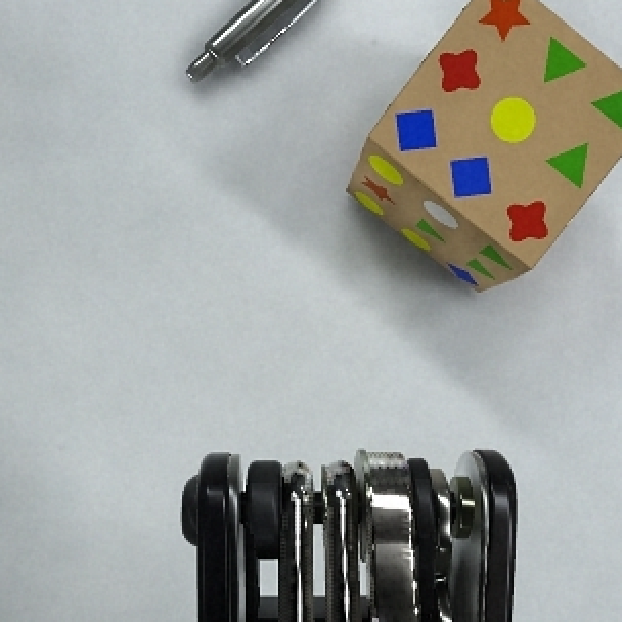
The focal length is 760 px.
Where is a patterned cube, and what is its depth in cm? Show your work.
Position in the image: (543, 142)
Edge pixels: (415, 245), (580, 34)
Size in pixels = √((580 − 415)² + (245 − 34)²) = 268 px
True size ≈ 6.9 cm
Depth = focal length × true size ÷ size in pixels = 760 × 6.9 ÷ 268 = 19.6 cm
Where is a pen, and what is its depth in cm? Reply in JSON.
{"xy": [219, 43], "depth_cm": 23.2}
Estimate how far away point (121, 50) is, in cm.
24.1
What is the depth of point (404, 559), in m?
0.10
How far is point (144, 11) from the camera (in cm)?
24.1
